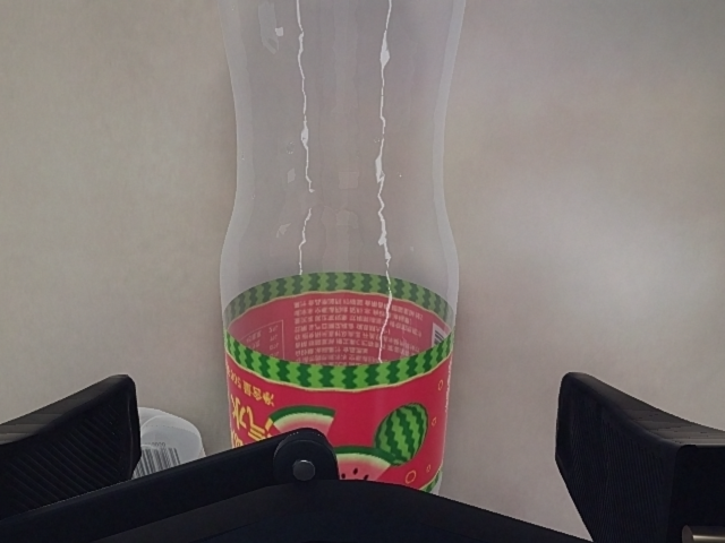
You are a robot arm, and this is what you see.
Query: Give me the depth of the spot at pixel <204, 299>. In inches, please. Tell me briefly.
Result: Roughly 10.0 in from the viewpoint.
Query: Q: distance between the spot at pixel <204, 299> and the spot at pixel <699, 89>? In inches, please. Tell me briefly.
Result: That's roughly 6.3 in.
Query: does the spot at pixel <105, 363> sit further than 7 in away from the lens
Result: yes
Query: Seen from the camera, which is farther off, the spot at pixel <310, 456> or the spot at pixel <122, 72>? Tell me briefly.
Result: The spot at pixel <122, 72>, by depth.
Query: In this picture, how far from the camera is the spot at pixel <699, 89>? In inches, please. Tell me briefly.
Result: Depth: 8.3 in.
